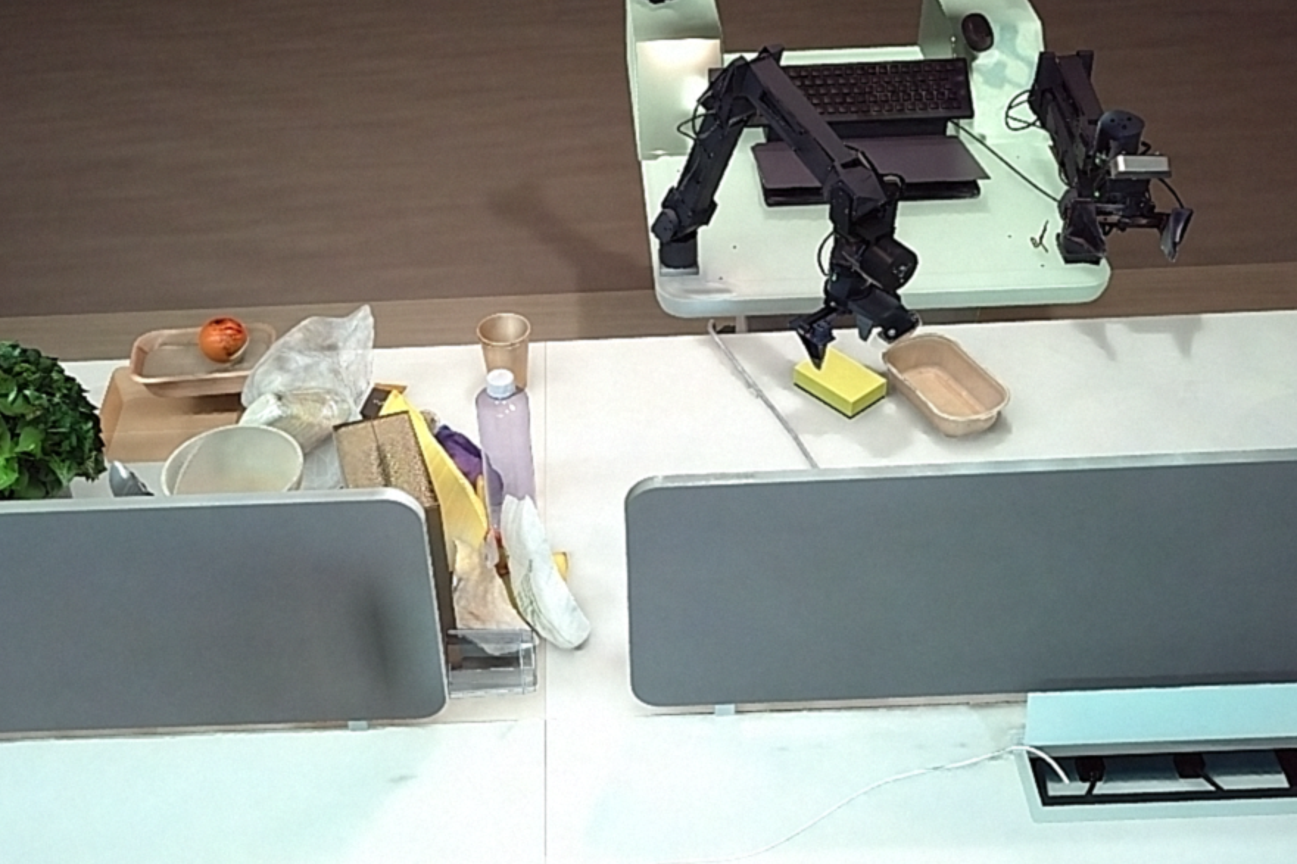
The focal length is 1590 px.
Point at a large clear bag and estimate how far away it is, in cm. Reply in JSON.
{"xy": [326, 367], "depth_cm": 202.0}
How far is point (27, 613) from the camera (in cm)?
164.5
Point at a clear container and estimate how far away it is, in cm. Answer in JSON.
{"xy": [488, 670], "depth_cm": 175.0}
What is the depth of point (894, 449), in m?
2.090
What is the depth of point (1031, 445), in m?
2.084
